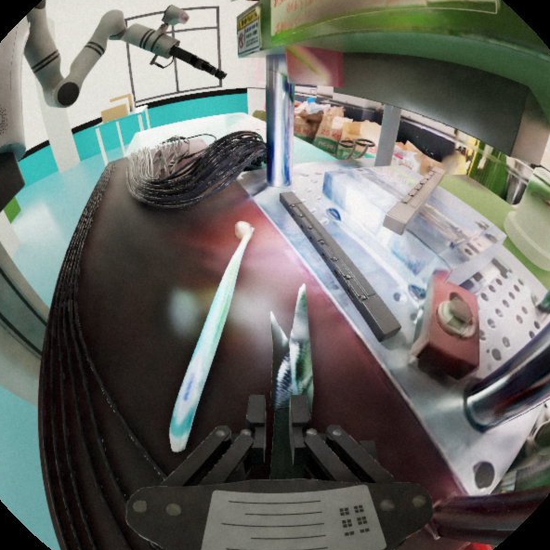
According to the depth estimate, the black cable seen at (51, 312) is 16.2 centimeters from the camera.
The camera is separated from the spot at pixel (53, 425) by 9.5 centimeters.
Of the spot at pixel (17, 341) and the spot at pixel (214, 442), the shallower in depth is the spot at pixel (214, 442).
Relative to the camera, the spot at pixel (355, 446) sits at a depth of 7.3 centimeters.
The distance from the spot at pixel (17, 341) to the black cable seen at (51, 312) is 29.1 centimeters.
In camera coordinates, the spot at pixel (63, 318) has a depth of 15.8 centimeters.
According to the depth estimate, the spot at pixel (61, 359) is 13.3 centimeters from the camera.
